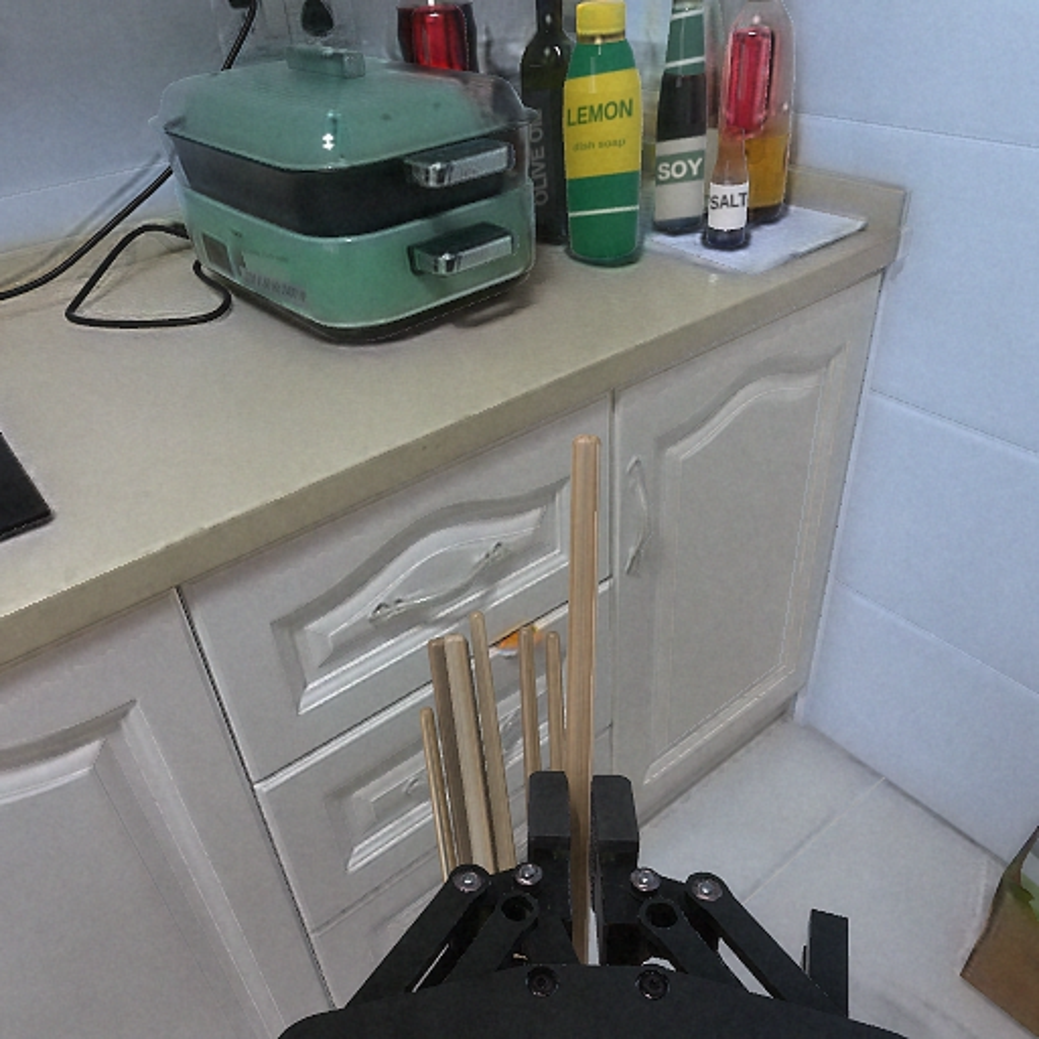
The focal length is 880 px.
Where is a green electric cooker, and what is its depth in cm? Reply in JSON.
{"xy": [439, 167], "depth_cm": 69.9}
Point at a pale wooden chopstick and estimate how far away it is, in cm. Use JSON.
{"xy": [457, 654], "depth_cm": 26.8}
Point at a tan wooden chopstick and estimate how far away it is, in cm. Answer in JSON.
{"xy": [433, 768], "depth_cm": 27.1}
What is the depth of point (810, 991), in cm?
13.1
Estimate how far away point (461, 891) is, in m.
0.147
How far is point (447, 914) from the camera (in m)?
0.143
